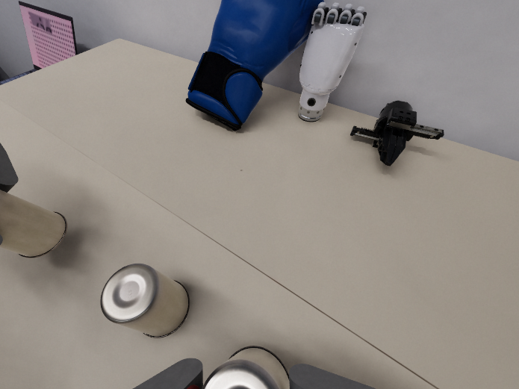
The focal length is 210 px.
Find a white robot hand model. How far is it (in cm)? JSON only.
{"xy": [328, 45], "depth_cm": 32.5}
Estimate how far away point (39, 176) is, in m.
0.353
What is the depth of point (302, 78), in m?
0.373
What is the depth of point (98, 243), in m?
0.281
